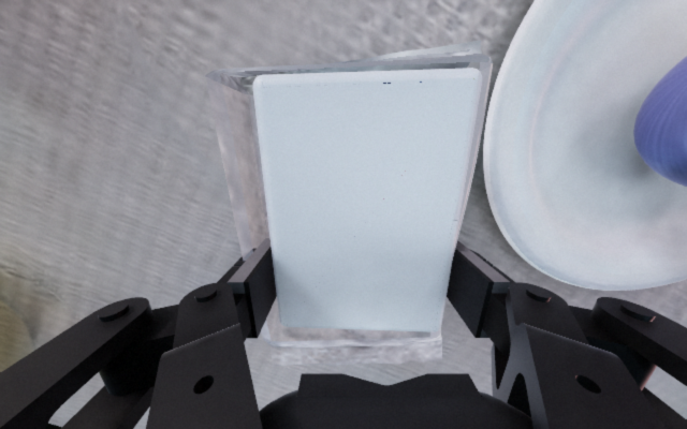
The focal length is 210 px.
Input: Need to know the nearer one: the spot at <355, 270> or the spot at <72, 209>. Answer in a sentence.
Output: The closer one is the spot at <355, 270>.
Input: Need to know the nearer one: the spot at <545, 263> or the spot at <253, 280>. Answer in a sentence.
Output: The closer one is the spot at <253, 280>.
Input: Range to the white packet near <356, 180>? Tell me briefly.
Output: 7.2 cm from the camera.
Input: Is the separation between the spot at <468, 311> and the camera under 20 cm? True or false?
Output: True.
Input: What's the camera's distance to the spot at <399, 177>? Tell me briefly.
Output: Close to 7.2 cm.
